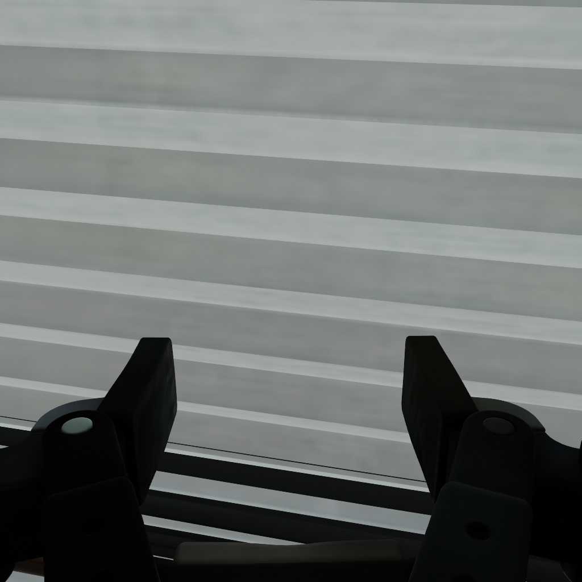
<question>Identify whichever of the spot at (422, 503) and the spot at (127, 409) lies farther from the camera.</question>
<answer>spot at (422, 503)</answer>
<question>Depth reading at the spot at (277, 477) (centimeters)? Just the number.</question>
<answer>29.3</answer>
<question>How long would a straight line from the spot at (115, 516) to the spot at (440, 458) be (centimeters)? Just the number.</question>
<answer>6.3</answer>
